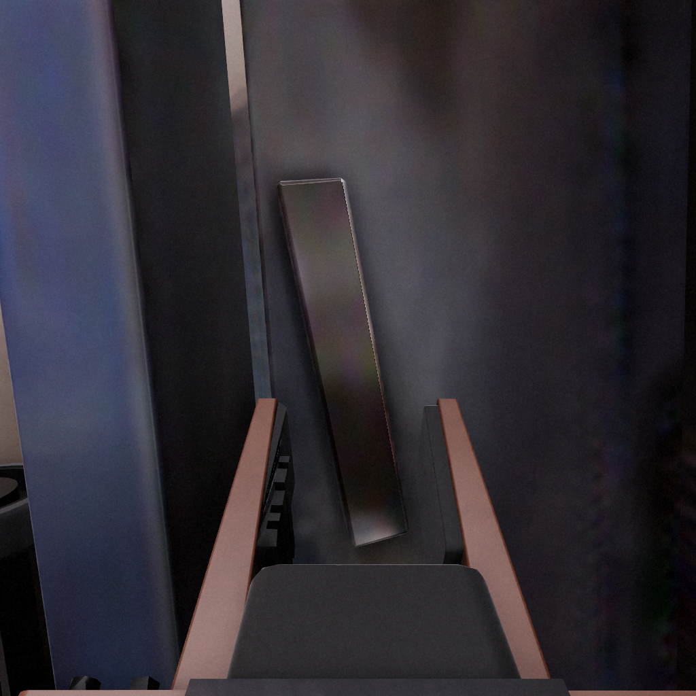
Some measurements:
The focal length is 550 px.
does the gripper's pointing line pass within 2 centimeters of the spot at <285, 222>
[A] No
[B] Yes
[A]
Is it a move to the right to line the TCP up with the spot at <312, 187>?
[A] No
[B] Yes
[A]
Does the hand's line of travel pass the spot at <316, 199> at a distance of 2 centimeters or less?
[A] Yes
[B] No
[B]
